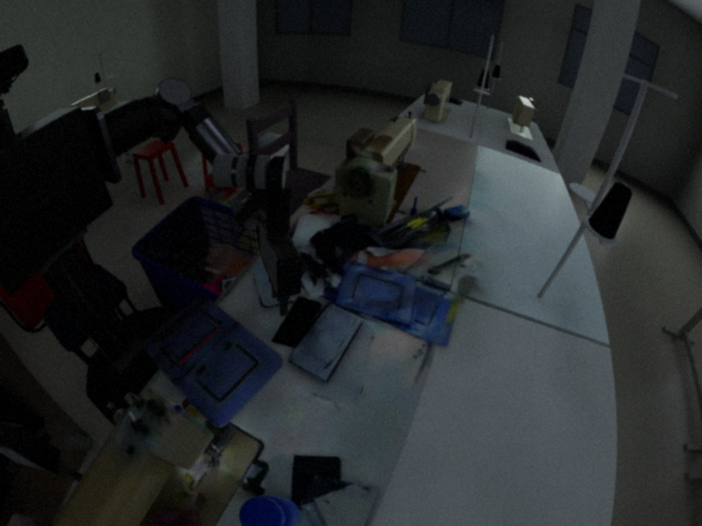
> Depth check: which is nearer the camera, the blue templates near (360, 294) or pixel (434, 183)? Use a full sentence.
In the comparison between the blue templates near (360, 294) and pixel (434, 183), the closer to the camera is the blue templates near (360, 294).
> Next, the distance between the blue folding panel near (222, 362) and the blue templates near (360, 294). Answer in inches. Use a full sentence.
The blue templates near (360, 294) lie at a distance from the blue folding panel near (222, 362) of about 14.0 in.
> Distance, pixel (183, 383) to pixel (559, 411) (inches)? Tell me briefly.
Straight-line distance, pixel (183, 383) to pixel (559, 411): 32.3 in.
